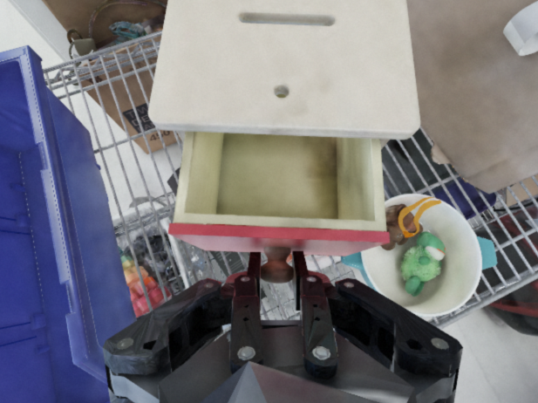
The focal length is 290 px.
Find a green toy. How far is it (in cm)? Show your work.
Position in the image: (431, 248)
Edges: (405, 285), (440, 239)
Size in the image = sqrt((440 - 405)^2 + (285 - 239)^2) = 58 px
True size ≈ 6.7 cm
Depth = focal length * true size / size in the image = 290 * 6.7 / 58 = 33.5 cm
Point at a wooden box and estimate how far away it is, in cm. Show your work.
Position in the image: (298, 64)
Edges: (148, 114), (419, 114)
Size in the image = 419 - 148 = 271 px
True size ≈ 14.9 cm
Depth = focal length * true size / size in the image = 290 * 14.9 / 271 = 15.9 cm
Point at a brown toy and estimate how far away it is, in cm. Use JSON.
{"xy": [398, 216], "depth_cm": 33.8}
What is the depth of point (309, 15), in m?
0.180
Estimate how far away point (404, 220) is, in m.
0.342
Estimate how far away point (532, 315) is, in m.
0.878
